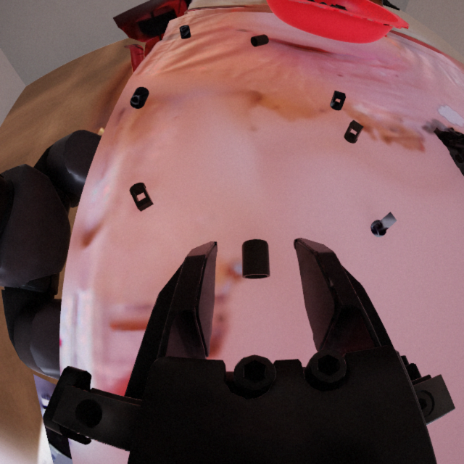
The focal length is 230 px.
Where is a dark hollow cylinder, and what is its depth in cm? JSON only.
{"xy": [253, 267], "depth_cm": 11.5}
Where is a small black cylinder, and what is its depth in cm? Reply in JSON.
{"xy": [143, 94], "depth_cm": 18.0}
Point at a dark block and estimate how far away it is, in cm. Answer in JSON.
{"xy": [148, 202], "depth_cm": 14.2}
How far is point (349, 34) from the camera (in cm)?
20.5
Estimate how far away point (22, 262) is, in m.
0.157
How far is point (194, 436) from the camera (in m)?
0.018
